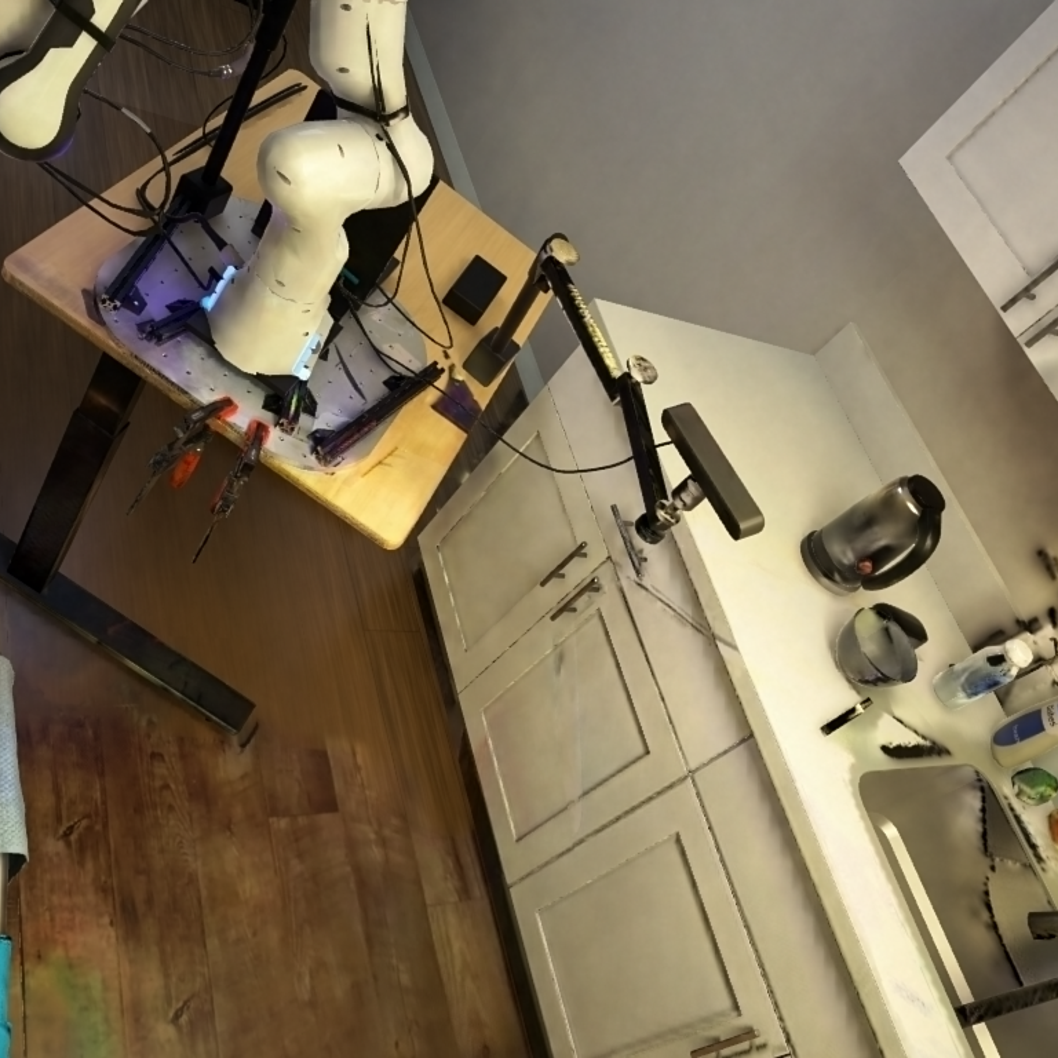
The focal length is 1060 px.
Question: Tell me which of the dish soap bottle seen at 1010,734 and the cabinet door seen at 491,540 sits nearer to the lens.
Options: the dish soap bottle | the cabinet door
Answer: the dish soap bottle

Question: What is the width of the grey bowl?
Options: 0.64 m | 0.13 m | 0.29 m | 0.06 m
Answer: 0.13 m

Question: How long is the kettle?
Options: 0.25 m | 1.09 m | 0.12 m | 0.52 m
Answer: 0.25 m

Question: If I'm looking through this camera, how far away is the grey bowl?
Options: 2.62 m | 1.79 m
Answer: 1.79 m

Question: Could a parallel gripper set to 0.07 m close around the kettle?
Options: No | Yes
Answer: No

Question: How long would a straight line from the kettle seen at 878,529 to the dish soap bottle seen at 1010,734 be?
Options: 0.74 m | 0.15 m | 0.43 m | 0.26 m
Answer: 0.43 m

